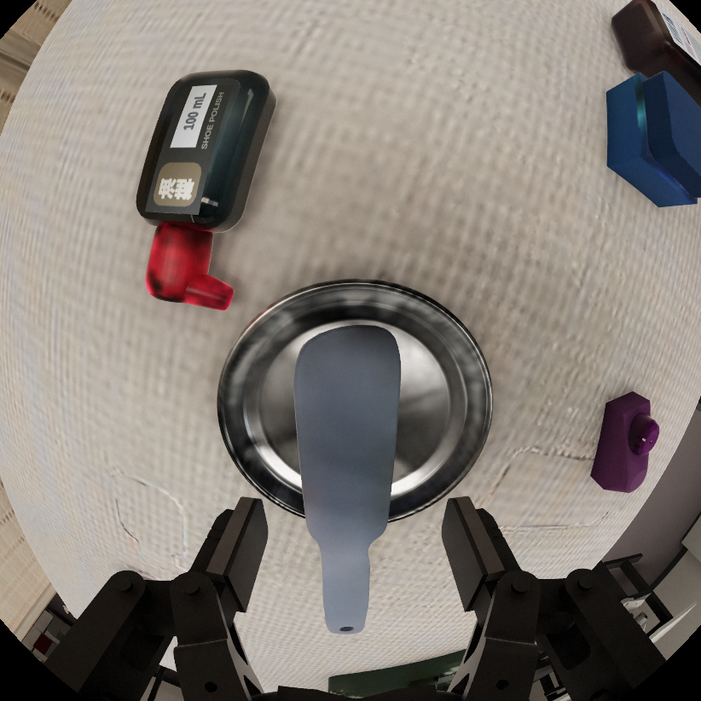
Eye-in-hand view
The z-distance from the camera to the blue-grey utensil at x=347, y=480 is 12.0cm.
Of the two, the dark green bottle at x=194, y=156 and the purple block at x=621, y=416, the farther is the purple block.
The z-distance from the camera to the spot at x=194, y=189 is 10.5cm.
The distance from the blue-grey utensil at x=347, y=480 to the purple block at x=621, y=416 is 18.0cm.
The range from the camera to the spot at x=230, y=441 is 15.4cm.
